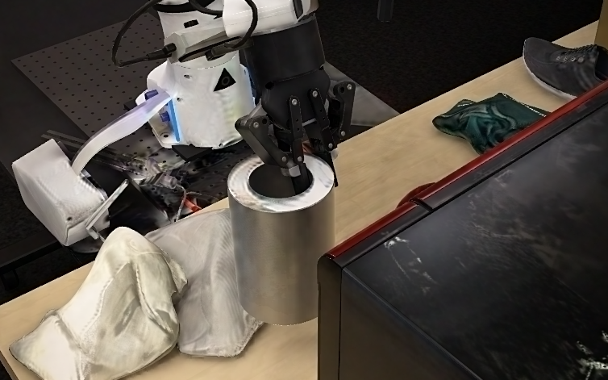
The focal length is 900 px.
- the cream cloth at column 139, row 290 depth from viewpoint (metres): 1.0
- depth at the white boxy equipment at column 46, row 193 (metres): 1.3
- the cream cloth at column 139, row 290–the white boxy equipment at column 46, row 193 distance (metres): 0.3
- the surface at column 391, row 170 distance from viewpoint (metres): 1.3
